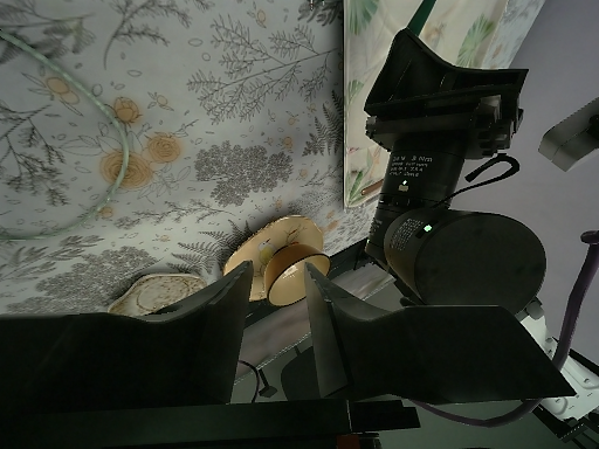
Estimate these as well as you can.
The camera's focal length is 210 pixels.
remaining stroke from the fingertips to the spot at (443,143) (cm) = 6.2
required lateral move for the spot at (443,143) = right
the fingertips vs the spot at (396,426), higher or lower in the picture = higher
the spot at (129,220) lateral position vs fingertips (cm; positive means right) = -17.1
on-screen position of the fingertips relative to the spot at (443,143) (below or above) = below
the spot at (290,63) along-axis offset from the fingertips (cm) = 19.5
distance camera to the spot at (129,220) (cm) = 23.0
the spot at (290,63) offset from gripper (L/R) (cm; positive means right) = +1.4
